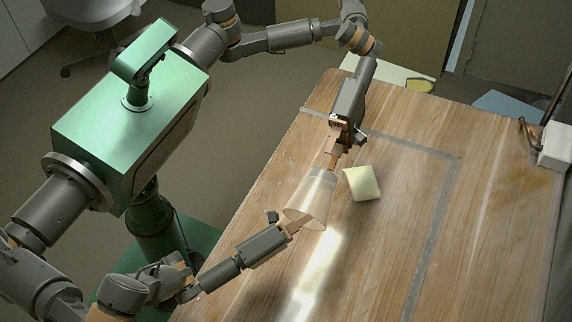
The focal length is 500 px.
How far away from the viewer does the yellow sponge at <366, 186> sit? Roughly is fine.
About 1.3 metres.

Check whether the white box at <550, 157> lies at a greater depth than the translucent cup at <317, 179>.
Yes.

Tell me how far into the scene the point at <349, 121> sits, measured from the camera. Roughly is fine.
About 1.0 metres.

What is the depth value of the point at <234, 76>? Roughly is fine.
About 2.9 metres.

